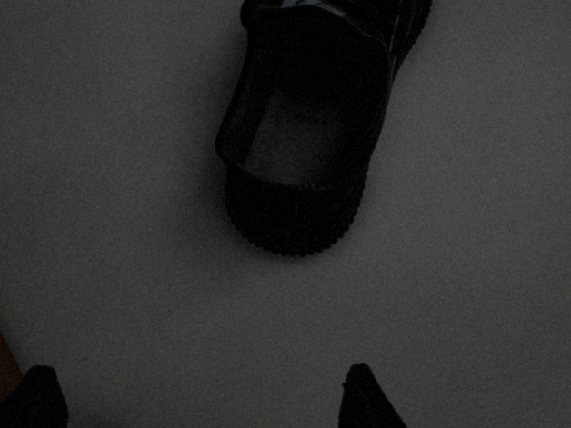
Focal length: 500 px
1. Sideways distance, fingertips to the surface at (24,323)?
Options: right 13.5 cm | left 13.5 cm
left 13.5 cm
2. How far must the fingertips go to be at the surface at (309,363)?
Options: 19.3 cm | 34.0 cm
19.3 cm
3. Given the gripper's current pointing direction, how far ahead of the fingertips is the surface at (24,323)?
Options: 15.8 cm | 5.5 cm | 26.7 cm | 9.3 cm
15.8 cm
4. i need the depth for the surface at (283,7)
Options: 47.0 cm | 5.1 cm | 22.5 cm | 10.7 cm
22.5 cm
5. Is the surface at (283,7) further left than the gripper is?
Options: Yes | No
No
